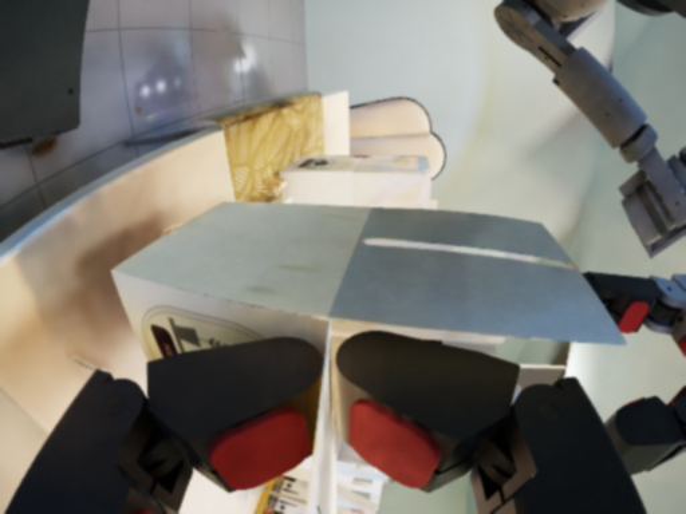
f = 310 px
- Estimate the true distance between pixel (421, 446) and the gold leaf-patterned table runner @ (268, 121). No need to be exact. Tell me briefly.
- Roughly 38 centimetres in a straight line.
- What's the z-distance of the gold leaf-patterned table runner @ (268, 121) from the camera? No need to be exact. Tell me briefly.
- The depth is 36 centimetres.
- For this photo, is pixel (239, 198) or pixel (383, 115) closer to the camera? Tell me briefly.
- Pixel (239, 198) sits closer.
- how about pixel (255, 382), is it farther than 13 centimetres from the camera
- nope
